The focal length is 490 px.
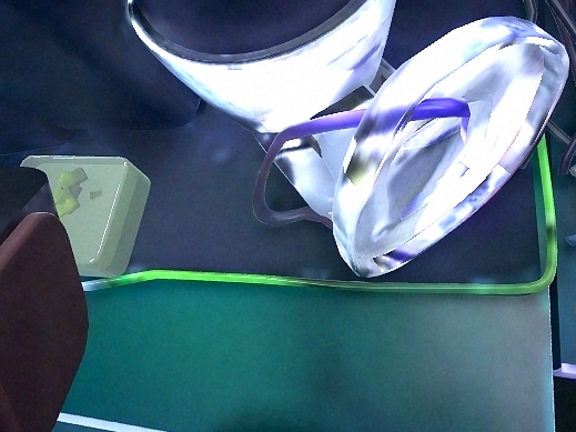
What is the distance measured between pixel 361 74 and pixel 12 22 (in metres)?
0.131

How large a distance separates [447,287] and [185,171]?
143mm

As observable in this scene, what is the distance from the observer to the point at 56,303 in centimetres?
8.2

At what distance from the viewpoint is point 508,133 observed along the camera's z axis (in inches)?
7.39

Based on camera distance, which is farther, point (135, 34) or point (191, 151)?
point (191, 151)

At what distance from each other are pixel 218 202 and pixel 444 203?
110 millimetres

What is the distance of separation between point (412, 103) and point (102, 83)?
0.491ft

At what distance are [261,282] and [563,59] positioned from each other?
144 millimetres

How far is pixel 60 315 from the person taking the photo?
0.274ft

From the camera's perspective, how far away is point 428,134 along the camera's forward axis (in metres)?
0.161

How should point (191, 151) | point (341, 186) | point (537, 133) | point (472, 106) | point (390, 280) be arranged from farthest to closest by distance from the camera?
point (191, 151), point (390, 280), point (537, 133), point (472, 106), point (341, 186)

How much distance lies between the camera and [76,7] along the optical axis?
0.184 metres

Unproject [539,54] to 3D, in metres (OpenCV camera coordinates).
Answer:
(0.078, -0.050, 0.151)

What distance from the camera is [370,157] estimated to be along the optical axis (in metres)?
0.122

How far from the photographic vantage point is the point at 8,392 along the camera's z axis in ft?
0.216

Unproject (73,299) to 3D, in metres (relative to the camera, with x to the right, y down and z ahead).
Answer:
(-0.039, 0.015, 0.090)

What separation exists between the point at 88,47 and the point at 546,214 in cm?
19.7

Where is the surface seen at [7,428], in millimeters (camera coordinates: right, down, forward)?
(-38, 29, 68)

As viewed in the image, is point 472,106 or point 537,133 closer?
point 472,106

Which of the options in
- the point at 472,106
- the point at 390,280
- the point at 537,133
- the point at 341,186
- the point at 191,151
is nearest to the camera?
the point at 341,186

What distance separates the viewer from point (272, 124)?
0.217m

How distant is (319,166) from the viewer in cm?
21.7

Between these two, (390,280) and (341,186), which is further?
(390,280)
